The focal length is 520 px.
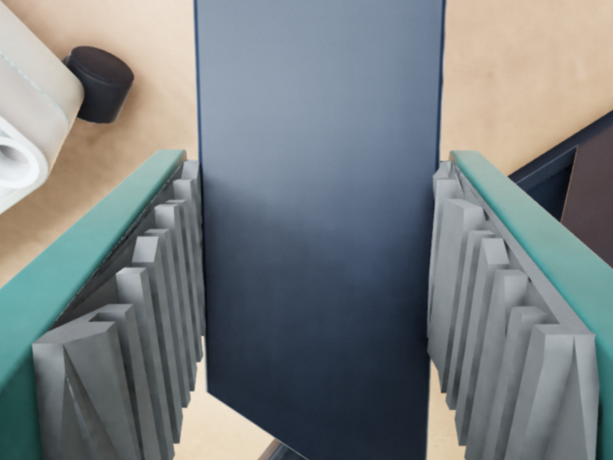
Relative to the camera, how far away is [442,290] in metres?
0.064

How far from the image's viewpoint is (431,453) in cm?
46.1

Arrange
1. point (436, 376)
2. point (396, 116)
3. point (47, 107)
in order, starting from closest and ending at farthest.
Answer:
point (396, 116)
point (47, 107)
point (436, 376)

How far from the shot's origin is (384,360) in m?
0.073

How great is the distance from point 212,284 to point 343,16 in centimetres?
3.9

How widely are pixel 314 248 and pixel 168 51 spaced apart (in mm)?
189

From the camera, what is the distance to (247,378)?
7.4cm

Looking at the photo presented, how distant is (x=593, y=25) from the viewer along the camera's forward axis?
236 millimetres

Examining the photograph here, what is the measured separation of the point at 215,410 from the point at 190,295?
0.358m

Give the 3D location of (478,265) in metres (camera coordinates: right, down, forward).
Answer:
(0.017, 0.003, 0.050)

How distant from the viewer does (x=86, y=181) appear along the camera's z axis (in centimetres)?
26.7

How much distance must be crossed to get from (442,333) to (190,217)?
0.034m

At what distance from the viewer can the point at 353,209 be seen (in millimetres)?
69

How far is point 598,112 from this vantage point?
264 mm

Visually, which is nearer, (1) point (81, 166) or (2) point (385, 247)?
(2) point (385, 247)

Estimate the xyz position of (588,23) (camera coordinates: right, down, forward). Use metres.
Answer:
(0.130, -0.095, 0.235)

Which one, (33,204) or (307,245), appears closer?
(307,245)
